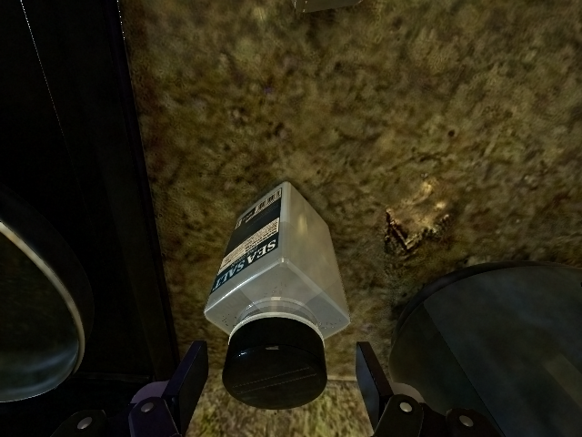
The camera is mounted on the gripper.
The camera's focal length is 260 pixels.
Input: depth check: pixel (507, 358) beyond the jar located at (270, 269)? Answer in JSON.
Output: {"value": true}
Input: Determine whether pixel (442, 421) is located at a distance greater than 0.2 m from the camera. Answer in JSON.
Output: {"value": false}
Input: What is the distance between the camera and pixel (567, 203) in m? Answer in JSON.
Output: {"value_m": 0.270}
